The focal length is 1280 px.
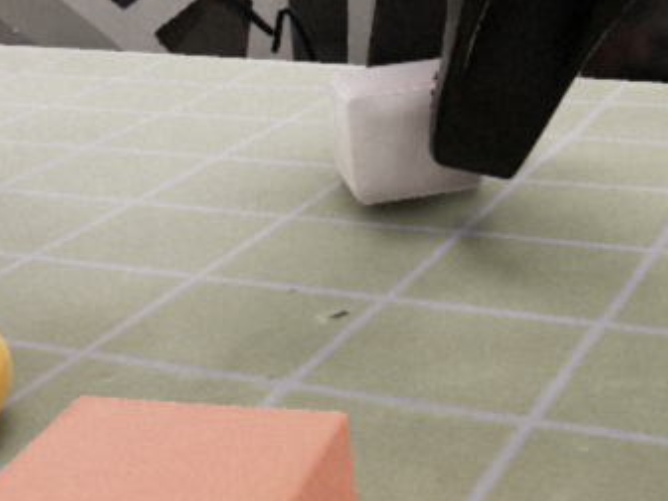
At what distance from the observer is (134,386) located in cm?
24.7

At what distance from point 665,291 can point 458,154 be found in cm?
6.4

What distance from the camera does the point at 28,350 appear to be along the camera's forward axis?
0.267m

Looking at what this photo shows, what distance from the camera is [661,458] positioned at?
0.202 meters

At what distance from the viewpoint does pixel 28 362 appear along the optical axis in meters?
0.261

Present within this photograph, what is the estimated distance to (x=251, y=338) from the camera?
0.260 m

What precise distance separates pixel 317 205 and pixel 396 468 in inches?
5.18

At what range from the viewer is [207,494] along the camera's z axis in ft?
0.458

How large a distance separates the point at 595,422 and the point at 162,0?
60.4cm

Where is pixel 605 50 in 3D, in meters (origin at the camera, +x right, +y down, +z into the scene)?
(0.157, -0.115, 0.726)

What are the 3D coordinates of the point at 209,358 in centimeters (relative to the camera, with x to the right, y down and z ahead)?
(-2.3, 2.1, 25.4)

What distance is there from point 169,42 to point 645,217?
531 millimetres

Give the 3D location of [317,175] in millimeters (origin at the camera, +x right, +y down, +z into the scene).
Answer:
(-4, -21, 354)

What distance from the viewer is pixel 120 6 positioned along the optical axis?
2.553 ft

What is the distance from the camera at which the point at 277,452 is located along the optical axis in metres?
0.146

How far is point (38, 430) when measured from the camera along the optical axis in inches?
9.25

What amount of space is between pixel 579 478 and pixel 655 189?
0.135 metres

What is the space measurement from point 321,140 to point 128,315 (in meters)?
0.124
